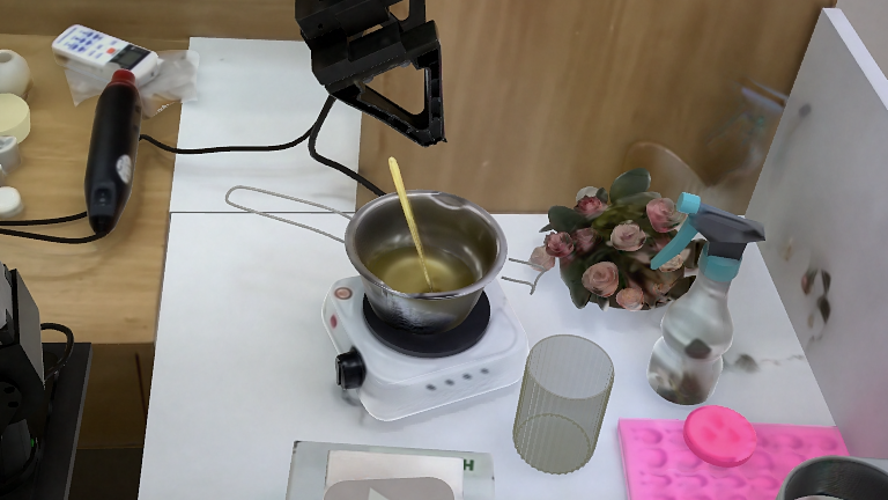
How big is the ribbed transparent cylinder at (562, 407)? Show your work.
Physical size ≈ 10.3 cm
Edges: (549, 473), (577, 335)
Apparent size = √((577 - 549)² + (473 - 335)²) = 141 px
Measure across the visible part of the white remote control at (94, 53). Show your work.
Physical size ≈ 10.8 cm
Edges: (54, 39), (152, 75)
Apparent size = √((152 - 54)² + (75 - 39)²) = 104 px
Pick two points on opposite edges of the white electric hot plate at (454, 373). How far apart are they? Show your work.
Physical size ≈ 14.5 cm
Edges: (337, 356), (516, 315)
Apparent size = √((516 - 337)² + (356 - 315)²) = 184 px
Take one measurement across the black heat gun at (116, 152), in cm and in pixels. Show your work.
Physical size ≈ 4.1 cm
Edges: (89, 148), (136, 155)
Apparent size = √((136 - 89)² + (155 - 148)²) = 48 px
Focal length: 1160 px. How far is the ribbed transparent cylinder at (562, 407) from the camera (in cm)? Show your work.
Depth = focal length · physical size / apparent size = 1160 · 10.3 / 141 = 84.7 cm
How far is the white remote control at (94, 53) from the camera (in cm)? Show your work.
Depth = focal length · physical size / apparent size = 1160 · 10.8 / 104 = 120.5 cm
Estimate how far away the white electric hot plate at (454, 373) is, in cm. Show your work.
Depth = focal length · physical size / apparent size = 1160 · 14.5 / 184 = 91.4 cm
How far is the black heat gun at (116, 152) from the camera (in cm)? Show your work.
Depth = focal length · physical size / apparent size = 1160 · 4.1 / 48 = 99.1 cm
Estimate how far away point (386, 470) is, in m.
0.69
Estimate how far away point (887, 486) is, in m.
0.63
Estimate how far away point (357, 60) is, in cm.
57.4
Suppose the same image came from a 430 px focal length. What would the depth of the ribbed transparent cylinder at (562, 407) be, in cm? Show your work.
Depth = focal length · physical size / apparent size = 430 · 10.3 / 141 = 31.4 cm
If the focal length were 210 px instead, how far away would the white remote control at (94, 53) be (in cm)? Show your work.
Depth = focal length · physical size / apparent size = 210 · 10.8 / 104 = 21.8 cm
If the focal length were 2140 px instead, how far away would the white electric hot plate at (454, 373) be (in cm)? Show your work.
Depth = focal length · physical size / apparent size = 2140 · 14.5 / 184 = 168.6 cm
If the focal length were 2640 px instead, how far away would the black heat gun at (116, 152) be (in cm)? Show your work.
Depth = focal length · physical size / apparent size = 2640 · 4.1 / 48 = 225.5 cm
